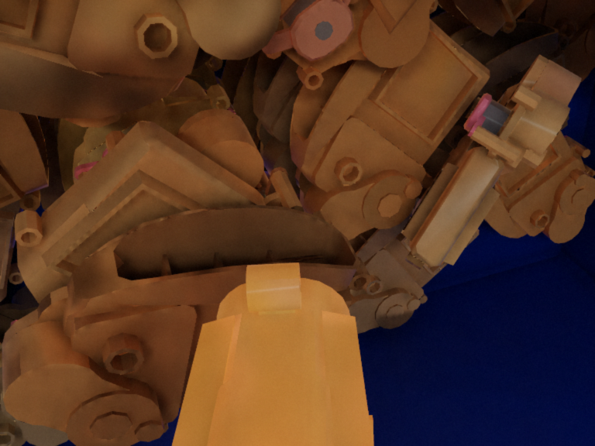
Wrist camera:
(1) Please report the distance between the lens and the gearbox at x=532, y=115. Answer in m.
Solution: 0.290 m.
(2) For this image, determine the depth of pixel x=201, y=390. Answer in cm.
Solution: 10.3 cm.
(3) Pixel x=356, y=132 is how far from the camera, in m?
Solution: 0.303 m.
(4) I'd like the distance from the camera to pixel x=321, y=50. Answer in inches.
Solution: 9.4 in.
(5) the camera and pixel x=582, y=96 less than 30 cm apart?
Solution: No.
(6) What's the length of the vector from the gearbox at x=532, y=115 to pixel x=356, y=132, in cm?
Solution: 7.1 cm.
